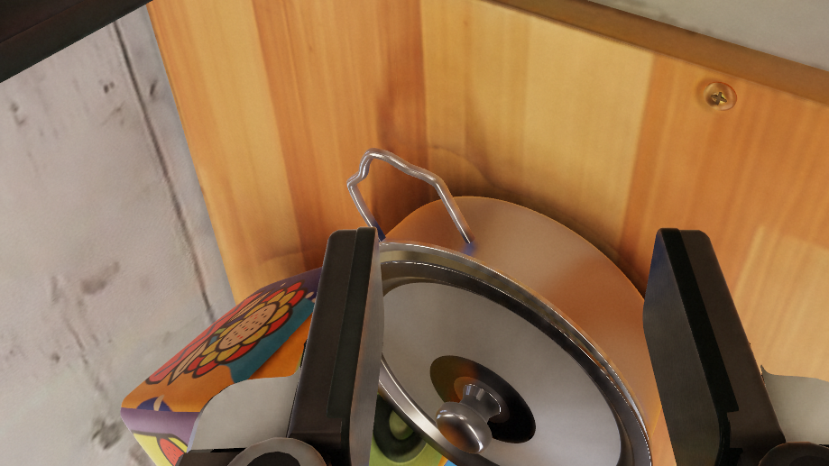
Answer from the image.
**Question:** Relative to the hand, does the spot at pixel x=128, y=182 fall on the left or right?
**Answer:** Left

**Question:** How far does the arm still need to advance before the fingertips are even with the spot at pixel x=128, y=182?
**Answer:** 5.3 in

